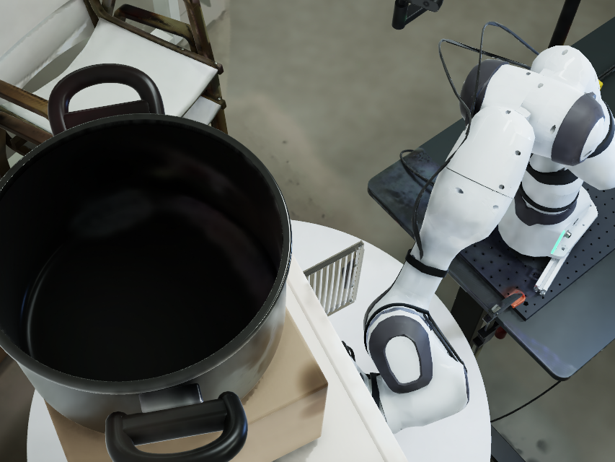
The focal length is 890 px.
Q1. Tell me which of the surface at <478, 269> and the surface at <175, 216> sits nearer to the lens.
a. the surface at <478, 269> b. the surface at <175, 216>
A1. b

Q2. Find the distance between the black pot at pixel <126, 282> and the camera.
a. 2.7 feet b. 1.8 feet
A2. a

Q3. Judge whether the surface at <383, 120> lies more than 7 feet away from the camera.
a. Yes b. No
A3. a

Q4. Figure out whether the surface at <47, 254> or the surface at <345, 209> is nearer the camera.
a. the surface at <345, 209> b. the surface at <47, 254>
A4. b

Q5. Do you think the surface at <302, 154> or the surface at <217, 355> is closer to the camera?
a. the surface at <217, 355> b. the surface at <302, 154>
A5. a

